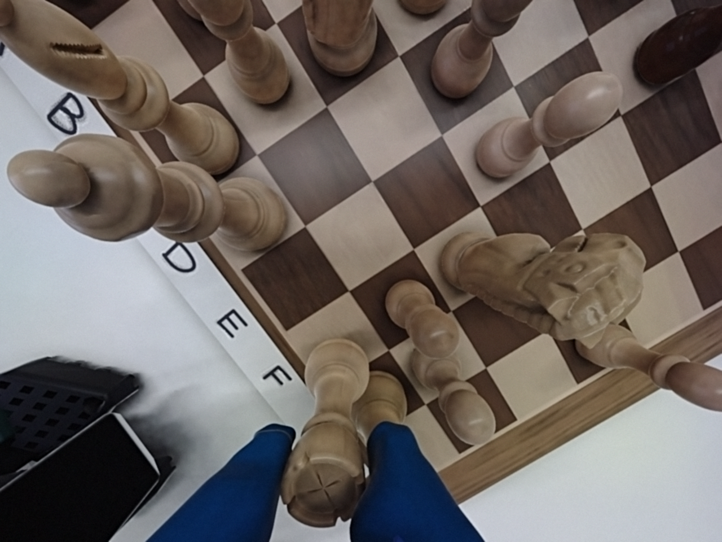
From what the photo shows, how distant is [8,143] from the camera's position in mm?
122

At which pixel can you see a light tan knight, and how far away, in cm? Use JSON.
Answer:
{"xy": [608, 272], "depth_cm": 5.6}

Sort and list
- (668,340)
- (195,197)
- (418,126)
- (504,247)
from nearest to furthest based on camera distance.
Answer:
(195,197) < (504,247) < (418,126) < (668,340)

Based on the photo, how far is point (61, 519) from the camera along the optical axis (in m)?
0.08

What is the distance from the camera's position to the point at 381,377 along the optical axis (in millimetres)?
126

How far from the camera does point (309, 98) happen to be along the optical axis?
0.368ft

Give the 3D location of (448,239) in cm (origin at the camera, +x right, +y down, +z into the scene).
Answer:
(4.5, -1.6, 12.4)

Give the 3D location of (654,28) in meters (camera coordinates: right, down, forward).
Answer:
(0.137, -0.113, 0.113)

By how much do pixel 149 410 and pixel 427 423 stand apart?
0.546 ft

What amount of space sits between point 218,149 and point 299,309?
0.08m

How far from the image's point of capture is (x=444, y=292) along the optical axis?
5.06 inches

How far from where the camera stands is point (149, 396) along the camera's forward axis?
14.5 cm

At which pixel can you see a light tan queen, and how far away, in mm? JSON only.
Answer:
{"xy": [70, 176], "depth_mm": 38}

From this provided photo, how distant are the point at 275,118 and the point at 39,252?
147mm

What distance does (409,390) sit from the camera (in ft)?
0.45

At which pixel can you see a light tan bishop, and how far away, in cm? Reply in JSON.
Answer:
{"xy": [115, 78], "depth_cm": 6.1}

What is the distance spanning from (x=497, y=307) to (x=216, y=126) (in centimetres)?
13.0

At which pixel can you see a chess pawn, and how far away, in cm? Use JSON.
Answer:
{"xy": [459, 68], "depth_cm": 9.9}

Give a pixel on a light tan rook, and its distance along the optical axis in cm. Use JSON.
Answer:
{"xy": [335, 486], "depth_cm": 5.5}

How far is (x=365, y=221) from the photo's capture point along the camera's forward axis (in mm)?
122

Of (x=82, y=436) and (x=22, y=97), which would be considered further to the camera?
(x=22, y=97)

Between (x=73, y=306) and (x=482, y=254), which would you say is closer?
(x=482, y=254)
